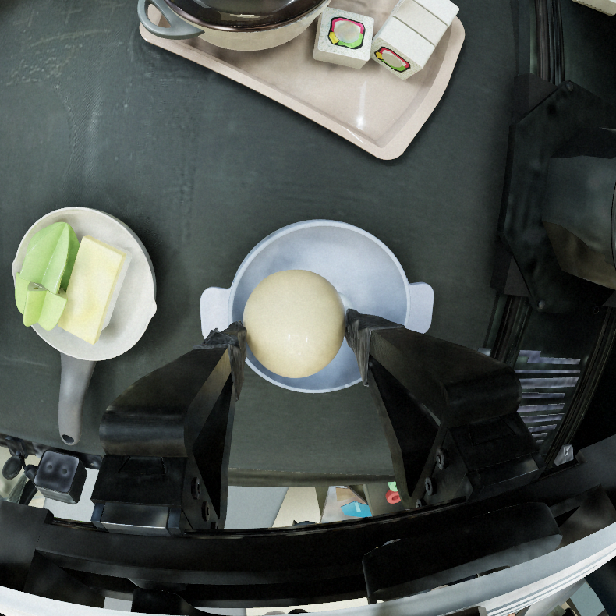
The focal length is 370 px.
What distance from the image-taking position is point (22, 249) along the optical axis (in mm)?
212

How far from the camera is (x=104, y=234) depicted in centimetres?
24.5

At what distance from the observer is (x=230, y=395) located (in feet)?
0.40

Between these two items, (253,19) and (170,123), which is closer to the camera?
(253,19)

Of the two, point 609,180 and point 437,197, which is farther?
point 437,197

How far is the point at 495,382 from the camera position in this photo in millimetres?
75

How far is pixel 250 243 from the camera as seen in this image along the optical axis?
0.881 feet

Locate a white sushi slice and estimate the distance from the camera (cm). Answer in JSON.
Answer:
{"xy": [394, 52], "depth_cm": 20.5}

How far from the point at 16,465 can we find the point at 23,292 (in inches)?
8.30

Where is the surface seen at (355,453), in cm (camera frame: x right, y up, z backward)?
(4.9, -14.5, -34.9)

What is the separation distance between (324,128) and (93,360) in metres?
0.25

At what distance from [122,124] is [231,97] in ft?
0.28

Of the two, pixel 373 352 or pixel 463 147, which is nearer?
pixel 373 352

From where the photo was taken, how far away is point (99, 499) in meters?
0.06

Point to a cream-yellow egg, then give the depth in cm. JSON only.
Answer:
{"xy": [306, 334], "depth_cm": 12.5}

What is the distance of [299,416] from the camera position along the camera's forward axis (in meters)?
0.32

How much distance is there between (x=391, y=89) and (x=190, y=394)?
262 mm

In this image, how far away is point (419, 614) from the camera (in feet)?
0.10

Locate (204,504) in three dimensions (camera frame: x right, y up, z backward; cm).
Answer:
(-2.4, -4.7, -7.7)
